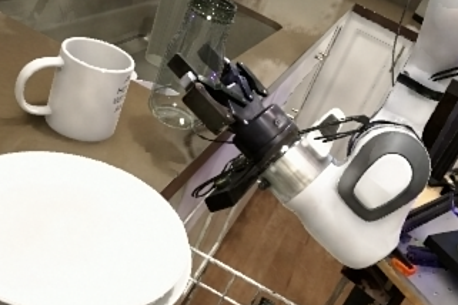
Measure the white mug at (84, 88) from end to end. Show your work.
Actual size ≈ 11.2 cm
Endpoints: (23, 68), (123, 102)
Apparent size = √((123 − 23)² + (102 − 68)²) = 106 px
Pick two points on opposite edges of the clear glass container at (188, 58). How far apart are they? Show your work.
Actual size ≈ 7.4 cm
Endpoints: (164, 50), (222, 70)
Apparent size = √((222 − 164)² + (70 − 50)²) = 61 px
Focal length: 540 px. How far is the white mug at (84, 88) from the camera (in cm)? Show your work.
Distance from the camera = focal length × actual size ÷ apparent size = 540 × 11.2 ÷ 106 = 57.1 cm
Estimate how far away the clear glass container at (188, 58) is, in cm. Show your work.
Distance from the camera = focal length × actual size ÷ apparent size = 540 × 7.4 ÷ 61 = 65.5 cm
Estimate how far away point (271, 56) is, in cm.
119.2
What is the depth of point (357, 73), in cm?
244.6
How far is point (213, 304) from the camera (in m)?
1.77
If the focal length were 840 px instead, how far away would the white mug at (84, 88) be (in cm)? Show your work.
Distance from the camera = focal length × actual size ÷ apparent size = 840 × 11.2 ÷ 106 = 88.8 cm
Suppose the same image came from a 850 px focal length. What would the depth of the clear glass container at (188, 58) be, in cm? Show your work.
Distance from the camera = focal length × actual size ÷ apparent size = 850 × 7.4 ÷ 61 = 103.1 cm
